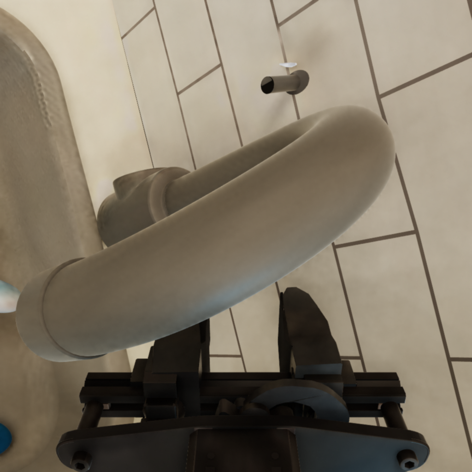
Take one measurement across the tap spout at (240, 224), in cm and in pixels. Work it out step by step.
True size ≈ 9.8 cm
Edge pixels: (19, 335), (395, 147)
Size in the image = sqrt((395 - 19)^2 + (335 - 147)^2) = 420 px
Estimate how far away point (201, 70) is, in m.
0.237
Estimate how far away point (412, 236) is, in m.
0.175
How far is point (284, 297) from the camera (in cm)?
17.1
